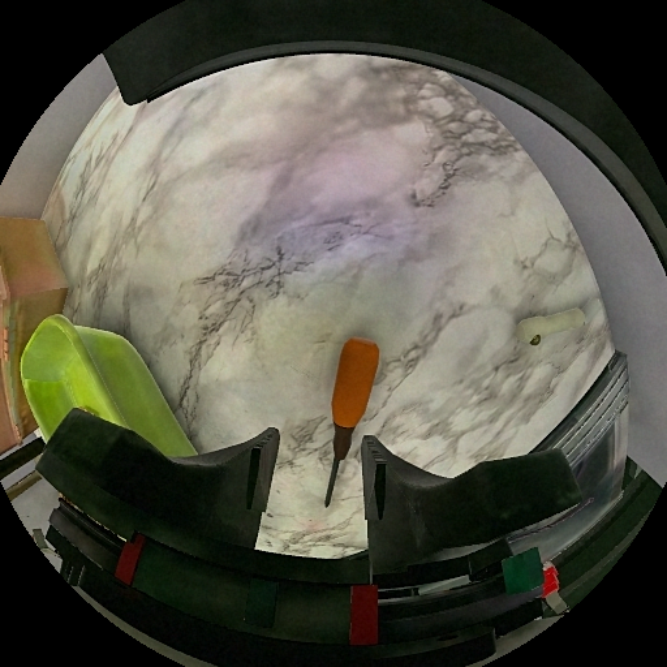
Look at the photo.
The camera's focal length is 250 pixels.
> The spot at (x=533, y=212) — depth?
15.1 centimeters
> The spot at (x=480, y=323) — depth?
17.7 centimeters
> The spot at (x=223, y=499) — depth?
6.3 centimeters
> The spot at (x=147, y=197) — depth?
16.6 centimeters
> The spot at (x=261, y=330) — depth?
18.9 centimeters
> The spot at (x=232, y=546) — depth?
1.9 centimeters
